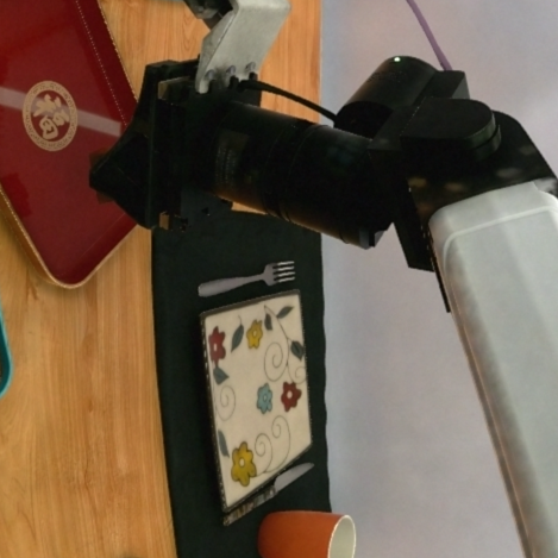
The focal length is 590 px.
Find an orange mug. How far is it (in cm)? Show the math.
Pixel: (334, 538)
Endpoints: (260, 555), (353, 555)
Span in the image = 353 - 260 = 93 px
True span ~ 11.6 cm
Distance from the camera = focal length * true span / span in the image = 590 * 11.6 / 93 = 73.6 cm
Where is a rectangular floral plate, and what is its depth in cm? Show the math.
Pixel: (259, 333)
Endpoints: (249, 300), (265, 484)
Span in the image = sqrt((265 - 249)**2 + (484 - 300)**2) = 185 px
True span ~ 21.5 cm
Distance from the camera = focal length * true span / span in the image = 590 * 21.5 / 185 = 68.6 cm
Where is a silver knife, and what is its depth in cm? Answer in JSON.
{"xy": [237, 511], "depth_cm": 63.0}
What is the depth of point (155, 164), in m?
0.312
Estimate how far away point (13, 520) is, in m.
0.366
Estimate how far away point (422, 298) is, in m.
0.839
